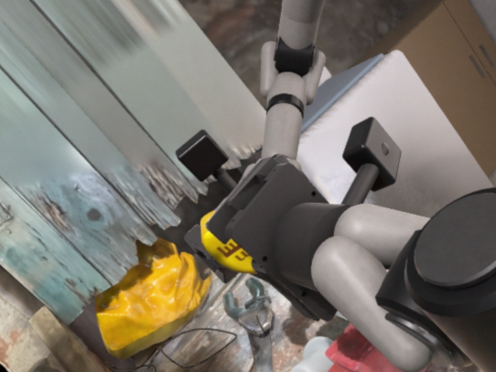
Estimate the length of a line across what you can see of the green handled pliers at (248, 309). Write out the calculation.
Physical size ≈ 6.6 cm
Edge pixels: (234, 318), (269, 297)
Size in pixels = sqrt((269 - 234)^2 + (318 - 297)^2) = 41 px
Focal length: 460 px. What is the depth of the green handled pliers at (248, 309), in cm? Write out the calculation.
Depth = focal length * physical size / size in pixels = 460 * 6.6 / 41 = 74.0 cm
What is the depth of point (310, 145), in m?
1.60
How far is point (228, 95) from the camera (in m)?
1.07
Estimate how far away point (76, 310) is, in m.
0.79
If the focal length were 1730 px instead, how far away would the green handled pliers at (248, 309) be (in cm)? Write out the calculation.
Depth = focal length * physical size / size in pixels = 1730 * 6.6 / 41 = 278.5 cm
